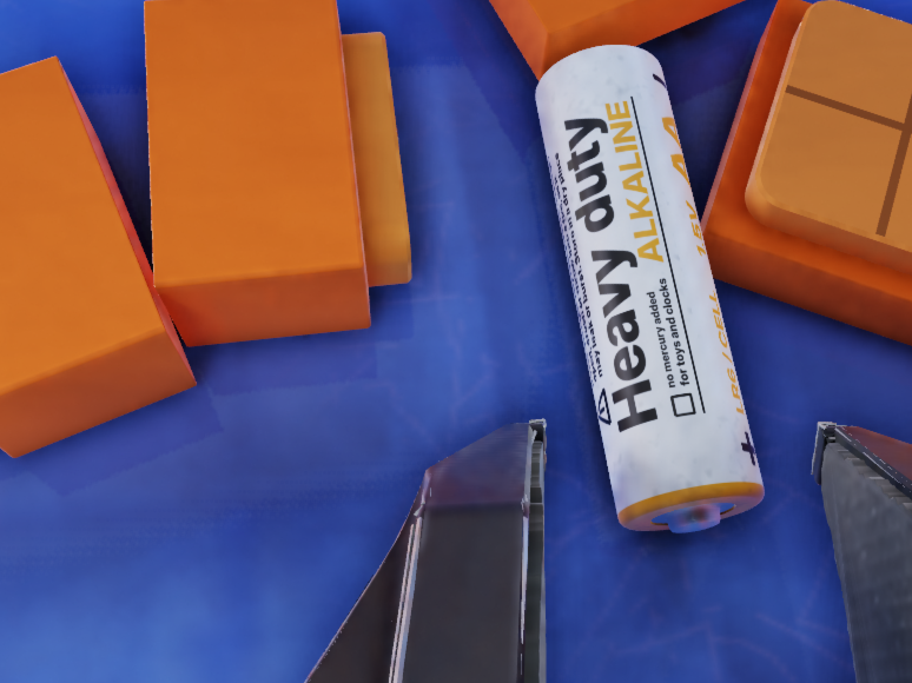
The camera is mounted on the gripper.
the battery located at [691, 375] width (real):
1.4 centimetres
viewer distance to the battery located at [691, 375]:
10.7 centimetres
approx. length of the battery located at [691, 375]:
5.0 centimetres
